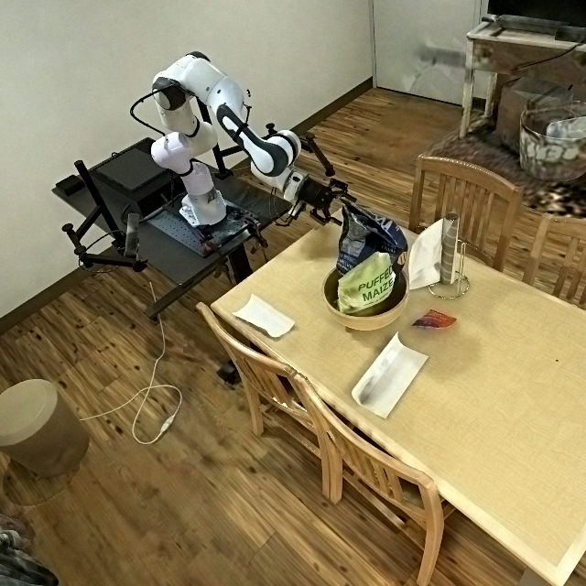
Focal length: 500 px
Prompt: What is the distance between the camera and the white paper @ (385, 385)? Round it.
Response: Roughly 5 feet from the viewpoint.

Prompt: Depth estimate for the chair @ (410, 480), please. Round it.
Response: Maybe 4 feet.

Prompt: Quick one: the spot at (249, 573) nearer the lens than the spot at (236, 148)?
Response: Yes

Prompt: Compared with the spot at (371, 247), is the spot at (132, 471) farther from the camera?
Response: Yes

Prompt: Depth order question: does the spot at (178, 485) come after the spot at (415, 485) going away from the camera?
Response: Yes

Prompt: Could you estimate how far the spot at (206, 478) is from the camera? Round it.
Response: Maybe 7 feet.

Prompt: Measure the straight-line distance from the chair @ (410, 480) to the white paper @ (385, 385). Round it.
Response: Straight line: 1 foot.

